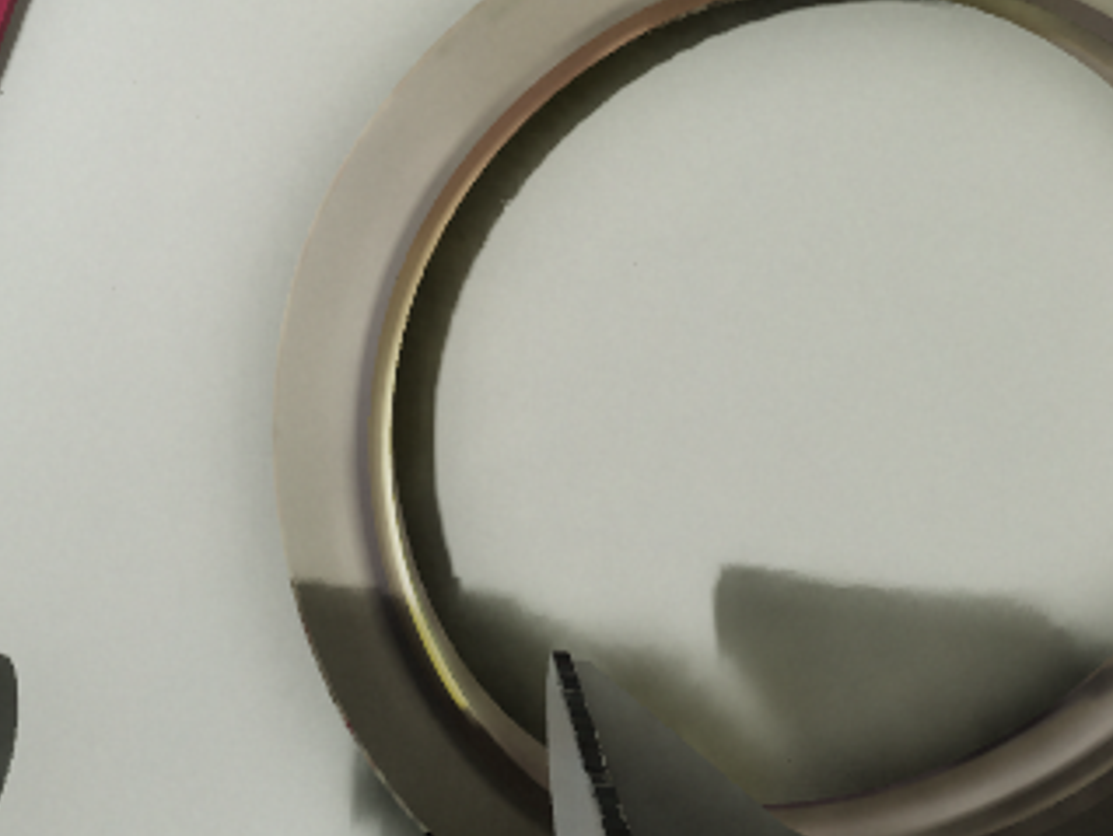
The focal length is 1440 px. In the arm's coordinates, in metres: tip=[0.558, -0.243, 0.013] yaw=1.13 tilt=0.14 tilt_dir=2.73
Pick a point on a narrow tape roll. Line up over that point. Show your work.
Narrow tape roll: at (1104, 753)
Spot straight below the gripper: (324, 560)
Offset right in the picture ≈ 0.066 m
Offset up in the picture ≈ -0.015 m
Picture right, in the arm's axes = (cos(yaw), sin(yaw)) = (cos(1.13), sin(1.13)) = (0.427, 0.904)
Picture up, in the arm's axes = (-sin(yaw), cos(yaw)) = (-0.904, 0.427)
Move = offset right × picture right + offset up × picture up = 0.066 × (0.427, 0.904) + (-0.015) × (-0.904, 0.427) = (0.042, 0.053) m
Goal = tip + move = (0.558, -0.243) + (0.042, 0.053) = (0.600, -0.190) m
Distance to move = √(0.042² + 0.053²) = 0.068 m
Lined up already (within 0.02 m)? 0.068 ≥ 0.02, so no
